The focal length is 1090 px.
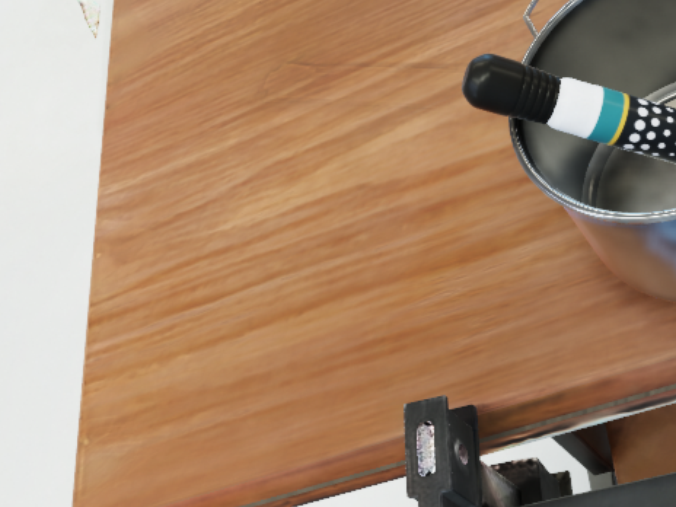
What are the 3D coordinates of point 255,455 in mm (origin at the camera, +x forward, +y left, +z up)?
(427, 32, -78)

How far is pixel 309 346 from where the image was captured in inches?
17.26

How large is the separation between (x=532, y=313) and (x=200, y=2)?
0.939 feet

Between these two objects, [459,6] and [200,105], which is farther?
[200,105]

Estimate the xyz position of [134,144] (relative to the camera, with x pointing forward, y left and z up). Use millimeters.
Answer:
(557, 103, 55)

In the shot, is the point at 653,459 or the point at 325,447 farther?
the point at 653,459

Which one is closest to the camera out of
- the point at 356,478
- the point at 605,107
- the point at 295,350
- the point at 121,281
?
the point at 605,107

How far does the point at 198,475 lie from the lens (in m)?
0.437

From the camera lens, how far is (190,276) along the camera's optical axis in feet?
1.615

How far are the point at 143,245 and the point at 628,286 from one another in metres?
0.239

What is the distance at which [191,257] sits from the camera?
1.632 feet

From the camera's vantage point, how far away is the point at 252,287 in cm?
46.9

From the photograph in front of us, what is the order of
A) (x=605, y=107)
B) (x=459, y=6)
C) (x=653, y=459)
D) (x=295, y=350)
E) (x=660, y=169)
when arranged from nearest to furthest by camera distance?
(x=605, y=107)
(x=660, y=169)
(x=295, y=350)
(x=459, y=6)
(x=653, y=459)

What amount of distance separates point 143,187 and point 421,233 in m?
0.166

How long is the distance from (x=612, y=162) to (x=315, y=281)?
130 mm

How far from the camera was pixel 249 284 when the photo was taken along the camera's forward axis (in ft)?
1.545

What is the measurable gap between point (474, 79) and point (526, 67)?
0.017m

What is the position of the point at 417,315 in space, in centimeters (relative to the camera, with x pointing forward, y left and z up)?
(41.8, -3.0, -2.4)

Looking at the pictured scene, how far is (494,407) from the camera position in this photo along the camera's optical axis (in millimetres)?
383

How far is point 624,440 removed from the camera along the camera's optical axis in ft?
3.554

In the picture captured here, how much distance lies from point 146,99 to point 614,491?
1.057 ft

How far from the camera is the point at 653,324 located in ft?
1.201

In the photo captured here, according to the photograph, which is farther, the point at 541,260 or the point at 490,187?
the point at 490,187
